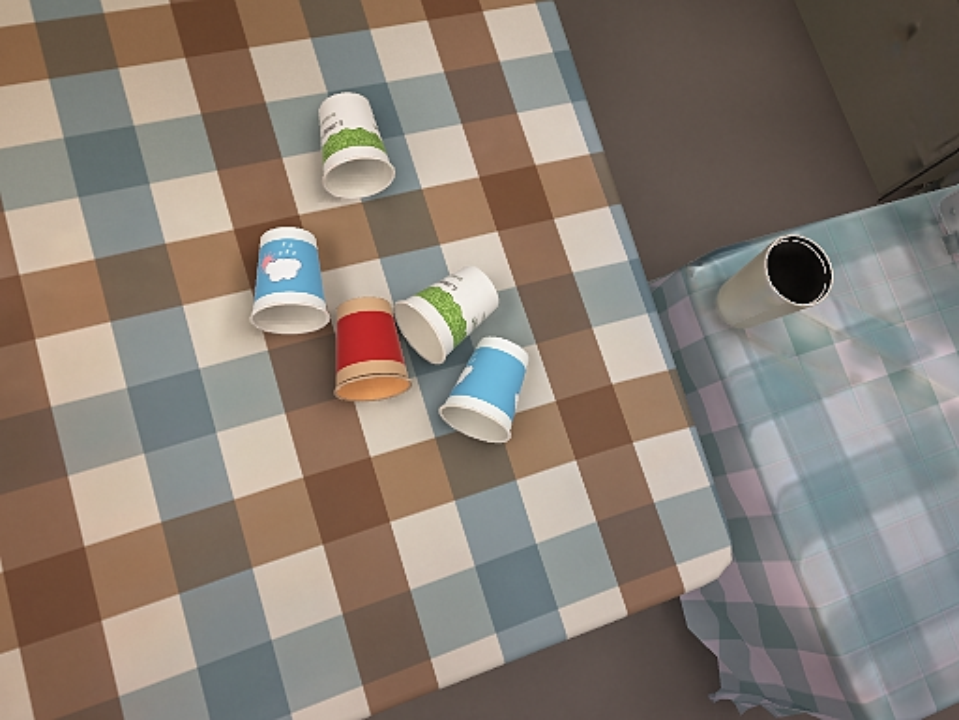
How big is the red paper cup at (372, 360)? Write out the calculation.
Real size: about 10.2 cm
Edges: (372, 296), (372, 400)
Size in pixels = 400 - 296 = 104 px
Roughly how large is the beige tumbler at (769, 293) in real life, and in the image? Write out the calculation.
Real size: about 13.4 cm
Edges: (731, 326), (823, 249)
Size in pixels = sqrt((823 - 731)^2 + (326 - 249)^2) = 120 px
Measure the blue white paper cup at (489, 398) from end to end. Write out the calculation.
Real size: about 10.1 cm
Edges: (468, 434), (520, 346)
Size in pixels = sqrt((520 - 468)^2 + (434 - 346)^2) = 102 px
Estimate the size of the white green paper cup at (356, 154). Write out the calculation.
Real size: about 10.1 cm
Edges: (354, 93), (359, 198)
Size in pixels = sqrt((359 - 354)^2 + (198 - 93)^2) = 105 px
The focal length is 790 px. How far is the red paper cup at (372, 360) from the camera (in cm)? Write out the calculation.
Depth = focal length * real size / size in pixels = 790 * 10.2 / 104 = 77.5 cm
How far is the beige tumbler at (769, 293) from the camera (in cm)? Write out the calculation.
Depth = focal length * real size / size in pixels = 790 * 13.4 / 120 = 88.2 cm
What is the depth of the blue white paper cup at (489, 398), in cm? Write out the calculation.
Depth = focal length * real size / size in pixels = 790 * 10.1 / 102 = 78.2 cm
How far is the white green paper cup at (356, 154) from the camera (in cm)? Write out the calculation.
Depth = focal length * real size / size in pixels = 790 * 10.1 / 105 = 76.0 cm
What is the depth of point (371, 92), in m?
0.831
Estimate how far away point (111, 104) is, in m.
0.772
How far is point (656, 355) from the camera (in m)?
0.828
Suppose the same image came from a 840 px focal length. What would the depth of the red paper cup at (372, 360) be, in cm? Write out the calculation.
Depth = focal length * real size / size in pixels = 840 * 10.2 / 104 = 82.4 cm
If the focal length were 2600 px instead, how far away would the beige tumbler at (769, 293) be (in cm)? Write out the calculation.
Depth = focal length * real size / size in pixels = 2600 * 13.4 / 120 = 290.3 cm
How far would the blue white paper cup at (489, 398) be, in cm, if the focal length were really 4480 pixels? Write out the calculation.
Depth = focal length * real size / size in pixels = 4480 * 10.1 / 102 = 443.6 cm
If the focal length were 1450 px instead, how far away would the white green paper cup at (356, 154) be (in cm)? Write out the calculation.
Depth = focal length * real size / size in pixels = 1450 * 10.1 / 105 = 139.5 cm
